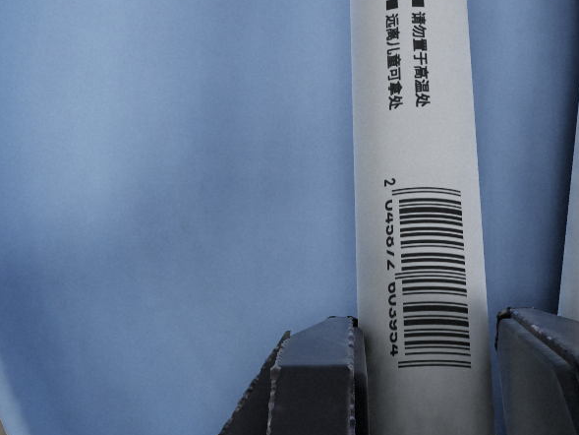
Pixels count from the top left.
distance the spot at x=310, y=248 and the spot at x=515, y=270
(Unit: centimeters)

2.7 centimeters

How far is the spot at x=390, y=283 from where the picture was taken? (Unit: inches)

4.1 inches

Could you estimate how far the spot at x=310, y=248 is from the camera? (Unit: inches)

5.5 inches

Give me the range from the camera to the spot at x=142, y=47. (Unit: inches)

5.8 inches

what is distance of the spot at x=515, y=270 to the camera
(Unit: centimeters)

13.7 centimeters

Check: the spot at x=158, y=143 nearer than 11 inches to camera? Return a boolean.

true

